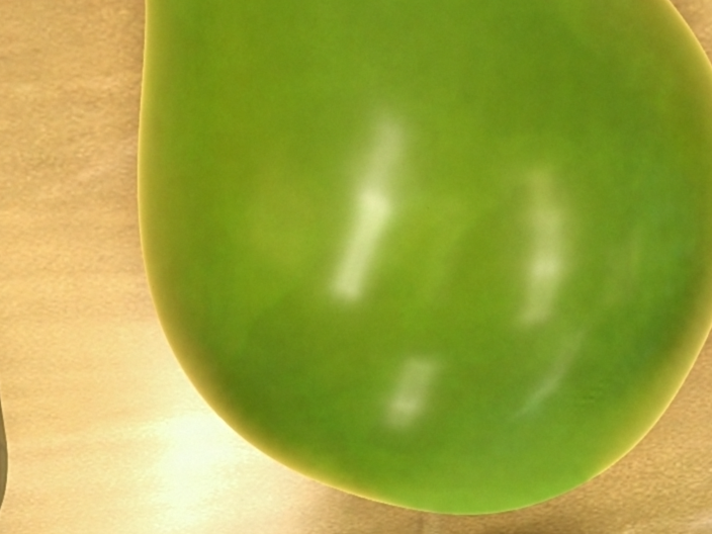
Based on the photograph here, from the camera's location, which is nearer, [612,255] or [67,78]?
[612,255]

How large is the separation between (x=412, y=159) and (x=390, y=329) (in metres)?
0.015

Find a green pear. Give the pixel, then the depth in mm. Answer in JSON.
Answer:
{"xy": [444, 159], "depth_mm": 135}

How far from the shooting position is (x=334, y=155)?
0.450 feet

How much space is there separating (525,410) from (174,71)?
4.7cm

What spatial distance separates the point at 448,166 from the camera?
0.135m

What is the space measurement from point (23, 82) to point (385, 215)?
0.078 m

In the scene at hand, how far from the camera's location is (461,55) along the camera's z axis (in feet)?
0.450

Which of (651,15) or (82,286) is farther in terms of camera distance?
(82,286)

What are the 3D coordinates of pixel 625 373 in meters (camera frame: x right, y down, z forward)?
(0.026, 0.010, 0.146)

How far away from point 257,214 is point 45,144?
0.068 meters

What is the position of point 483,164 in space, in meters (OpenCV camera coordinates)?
(0.011, -0.009, 0.135)

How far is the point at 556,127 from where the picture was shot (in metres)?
0.137

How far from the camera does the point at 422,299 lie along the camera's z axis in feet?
0.448

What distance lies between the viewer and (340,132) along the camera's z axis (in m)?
0.137

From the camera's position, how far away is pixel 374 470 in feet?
0.493

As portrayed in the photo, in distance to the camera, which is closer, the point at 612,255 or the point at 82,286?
the point at 612,255

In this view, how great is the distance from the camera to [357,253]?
137 millimetres
